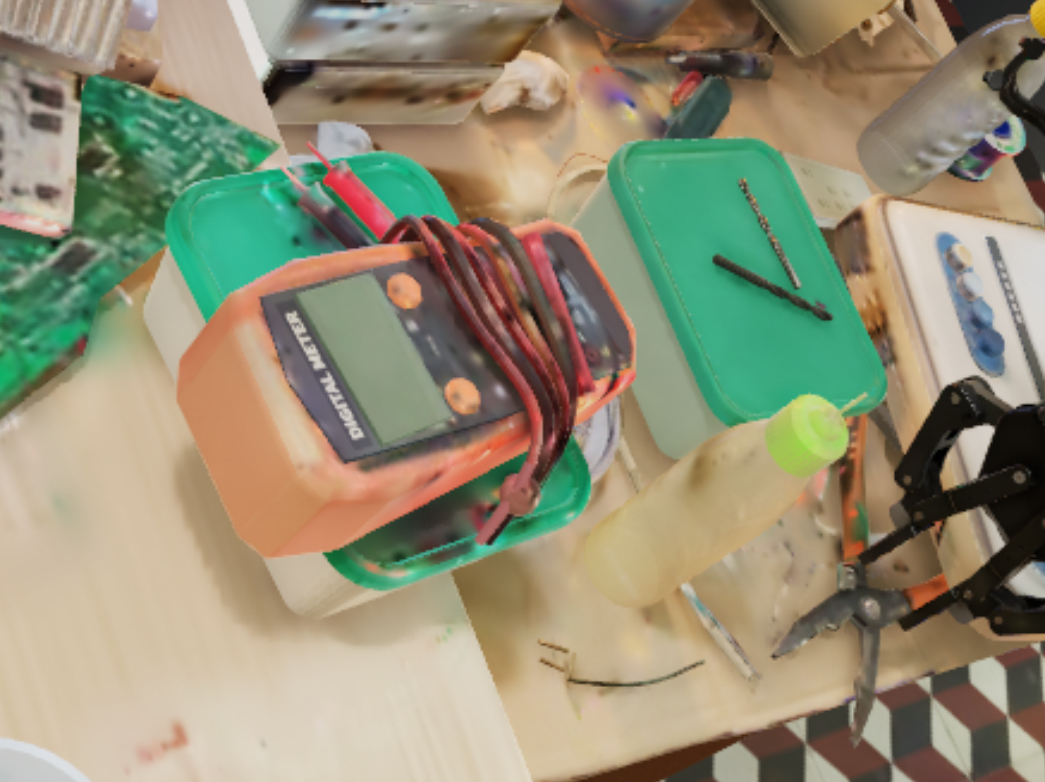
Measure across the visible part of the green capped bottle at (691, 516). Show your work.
Actual span ≈ 4.8 cm
Endpoints: (663, 473), (720, 559)
Span in pixels = √((720 - 663)² + (559 - 473)²) = 103 px
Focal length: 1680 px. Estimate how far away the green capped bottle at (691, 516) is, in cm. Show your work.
Distance from the camera = focal length × actual span / span in pixels = 1680 × 4.8 / 103 = 78.3 cm
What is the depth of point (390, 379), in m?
0.567
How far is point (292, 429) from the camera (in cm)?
54.1
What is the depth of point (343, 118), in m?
0.866
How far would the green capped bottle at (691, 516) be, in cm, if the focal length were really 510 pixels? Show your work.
Distance from the camera = focal length × actual span / span in pixels = 510 × 4.8 / 103 = 23.8 cm
